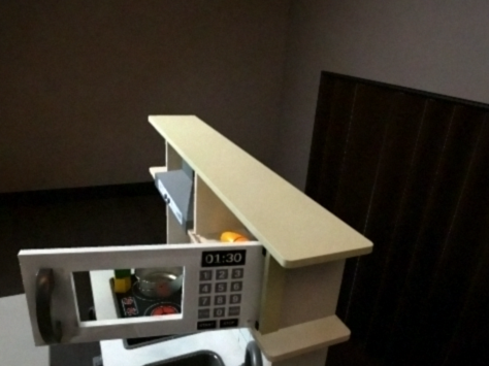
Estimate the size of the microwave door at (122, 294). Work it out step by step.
Physical size ≈ 26.3 cm
Edges: (25, 298), (261, 289)
Size in pixels = √((261 − 25)² + (298 − 289)²) = 236 px
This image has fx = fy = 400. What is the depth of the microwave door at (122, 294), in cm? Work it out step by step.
Distance from the camera = focal length × physical size ÷ size in pixels = 400 × 26.3 ÷ 236 = 44.6 cm
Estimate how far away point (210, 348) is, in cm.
84.7
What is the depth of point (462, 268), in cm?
123.4
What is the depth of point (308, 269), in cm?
50.5
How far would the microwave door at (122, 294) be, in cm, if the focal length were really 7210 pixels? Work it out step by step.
Distance from the camera = focal length × physical size ÷ size in pixels = 7210 × 26.3 ÷ 236 = 803.5 cm
